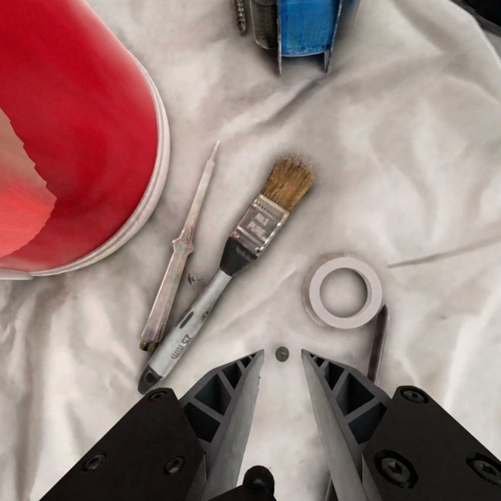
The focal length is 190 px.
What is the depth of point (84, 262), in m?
0.120
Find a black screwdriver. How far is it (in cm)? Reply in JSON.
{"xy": [379, 342], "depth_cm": 10.8}
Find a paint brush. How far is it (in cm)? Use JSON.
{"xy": [276, 199], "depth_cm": 11.7}
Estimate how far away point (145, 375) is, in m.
0.122
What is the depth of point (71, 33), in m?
0.075
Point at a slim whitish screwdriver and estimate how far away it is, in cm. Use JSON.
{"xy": [151, 331], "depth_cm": 11.8}
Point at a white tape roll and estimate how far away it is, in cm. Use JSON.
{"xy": [353, 324], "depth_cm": 11.0}
